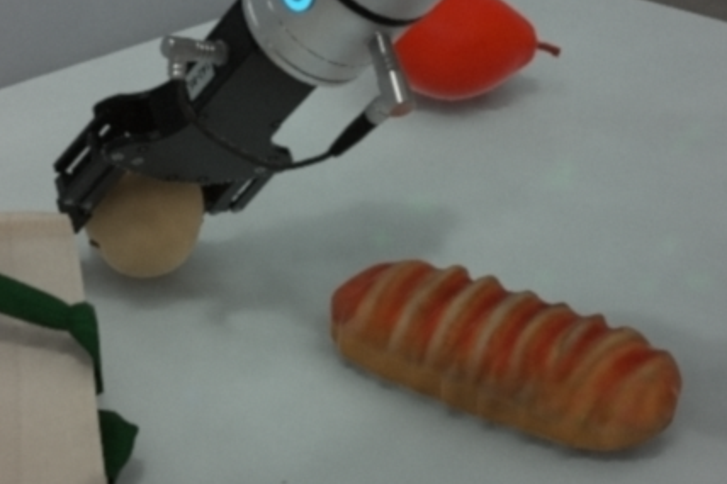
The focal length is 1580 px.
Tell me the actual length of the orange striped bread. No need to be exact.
14 centimetres

